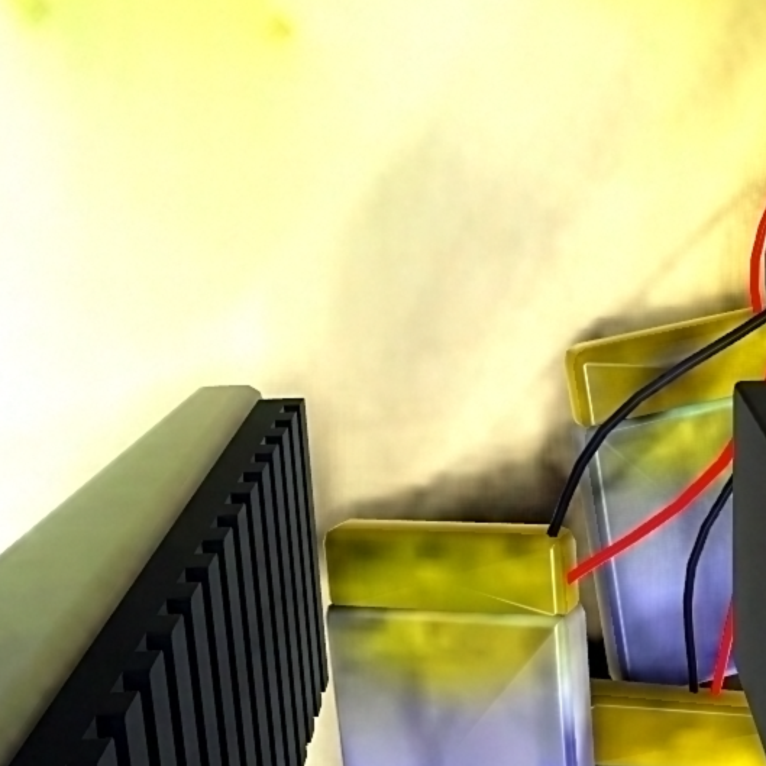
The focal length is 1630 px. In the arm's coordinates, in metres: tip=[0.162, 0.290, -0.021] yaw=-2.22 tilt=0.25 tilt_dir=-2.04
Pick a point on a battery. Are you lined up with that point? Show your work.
Battery: at (461, 692)
Going straight down, the gripper lands at: (463, 477)
Gap right in the picture ~ -0.003 m
Gap up in the picture ~ -0.014 m
Picture right, in the arm's axes = (cos(yaw), sin(yaw)) = (cos(-2.22), sin(-2.22)) = (-0.605, -0.797)
Picture up, in the arm's axes = (-sin(yaw), cos(yaw)) = (0.797, -0.605)
Move = gap right * picture right + gap up * picture up = -0.003 * (-0.605, -0.797) + (-0.014) * (0.797, -0.605) = (-0.009, 0.011) m
New position = tip + move = (0.162, 0.290) + (-0.009, 0.011) = (0.153, 0.301) m
Length of the move = sqrt((-0.009)**2 + 0.011**2) = 0.014 m
Lined up (within 0.02 m)? 0.014 < 0.02, so yes
